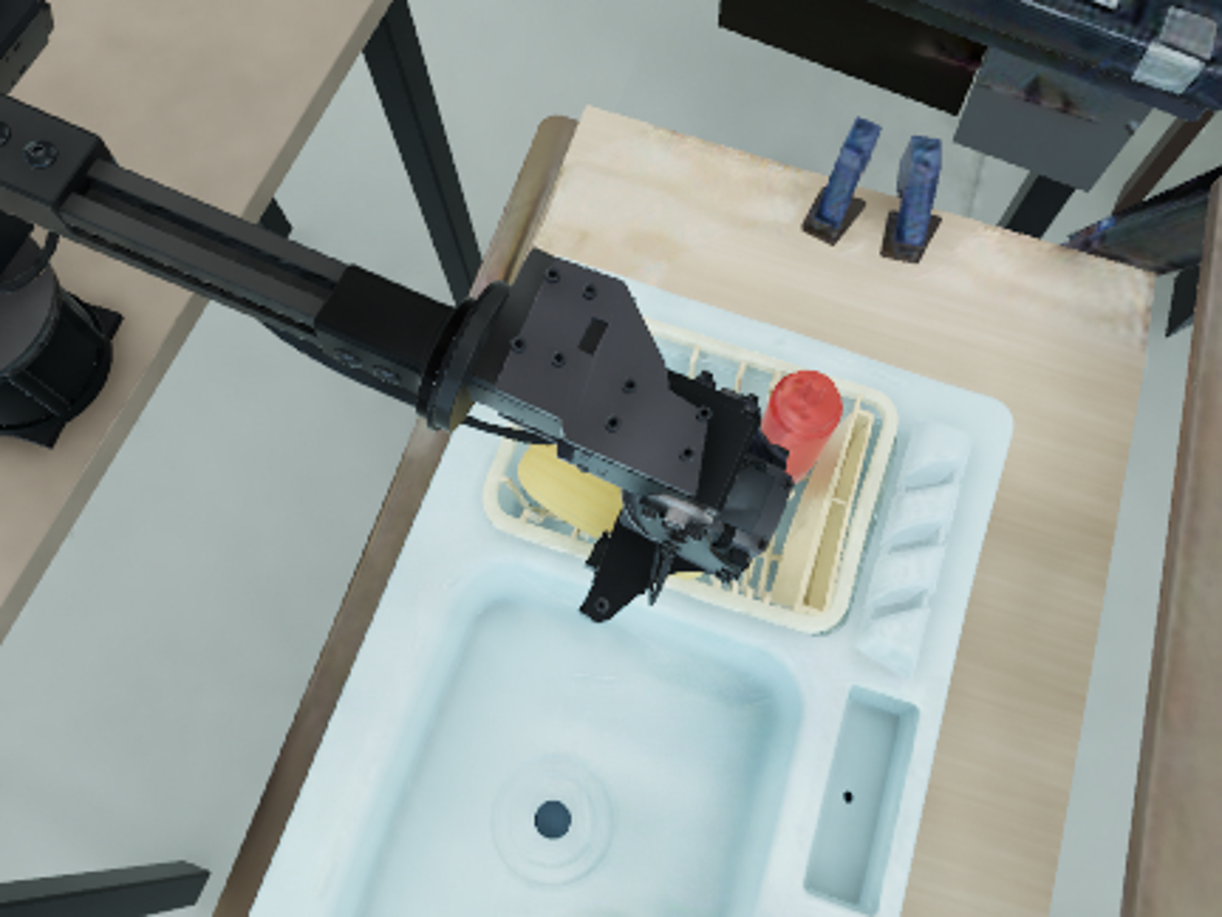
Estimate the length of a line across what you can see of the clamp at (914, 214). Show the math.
Actual span ≈ 7.6 cm
Edge pixels: (905, 262), (929, 139)
Span in the image = √((929 − 905)² + (262 − 139)²) = 125 px
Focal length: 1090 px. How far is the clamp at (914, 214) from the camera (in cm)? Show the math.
Depth = focal length × actual span / span in the image = 1090 × 7.6 / 125 = 66.3 cm
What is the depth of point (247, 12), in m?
0.727
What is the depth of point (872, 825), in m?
0.527
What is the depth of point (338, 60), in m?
0.722
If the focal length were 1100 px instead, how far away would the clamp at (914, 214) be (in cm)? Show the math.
Depth = focal length × actual span / span in the image = 1100 × 7.6 / 125 = 66.9 cm
